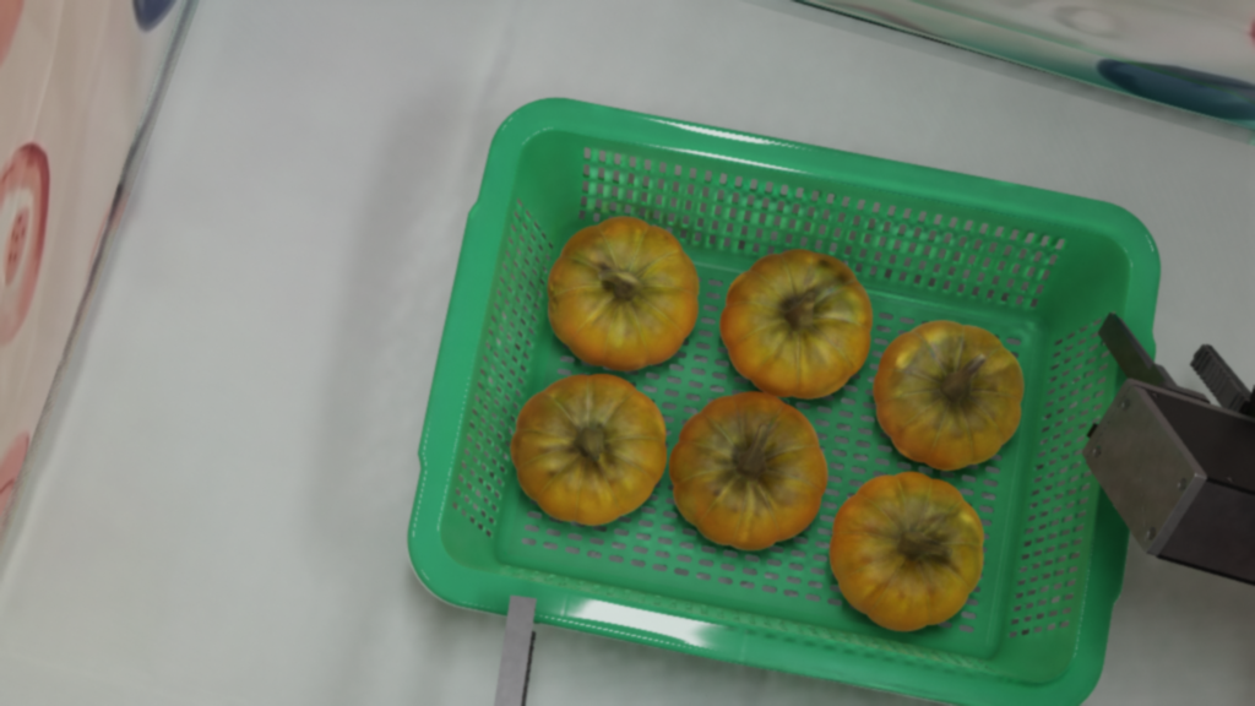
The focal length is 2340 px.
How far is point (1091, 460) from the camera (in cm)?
103.6
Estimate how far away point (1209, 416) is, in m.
1.03
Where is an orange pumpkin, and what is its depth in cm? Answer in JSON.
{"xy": [650, 302], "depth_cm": 121.5}
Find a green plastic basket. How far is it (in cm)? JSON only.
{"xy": [1075, 288], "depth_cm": 122.3}
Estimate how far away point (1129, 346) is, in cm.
111.9
